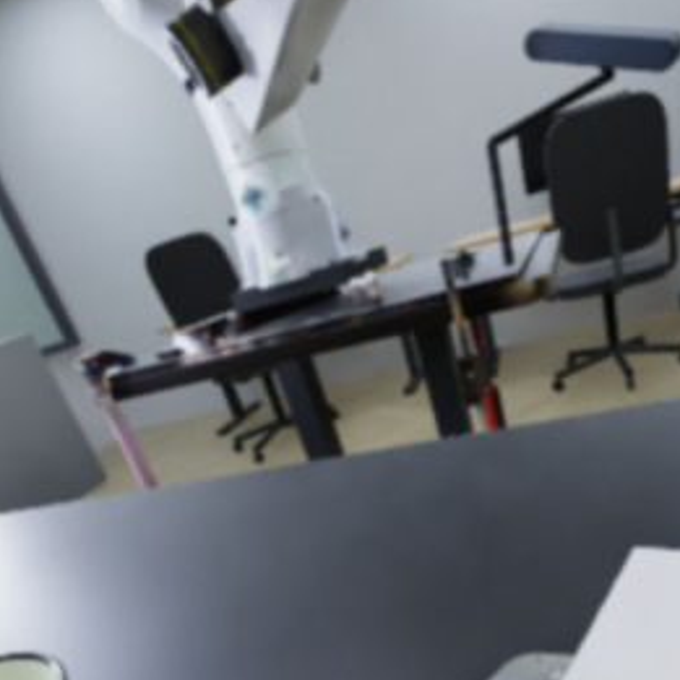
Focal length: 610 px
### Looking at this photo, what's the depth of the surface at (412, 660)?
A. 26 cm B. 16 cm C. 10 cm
A

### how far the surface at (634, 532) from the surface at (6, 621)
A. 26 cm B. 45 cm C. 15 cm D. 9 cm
B

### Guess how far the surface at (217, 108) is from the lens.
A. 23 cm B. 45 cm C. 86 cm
C

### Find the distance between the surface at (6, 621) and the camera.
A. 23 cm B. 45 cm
B

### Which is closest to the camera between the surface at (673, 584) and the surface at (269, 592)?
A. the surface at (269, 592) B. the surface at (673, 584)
B

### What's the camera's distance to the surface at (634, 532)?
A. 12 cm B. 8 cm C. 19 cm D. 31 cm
D

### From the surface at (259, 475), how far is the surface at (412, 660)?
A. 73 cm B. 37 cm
B

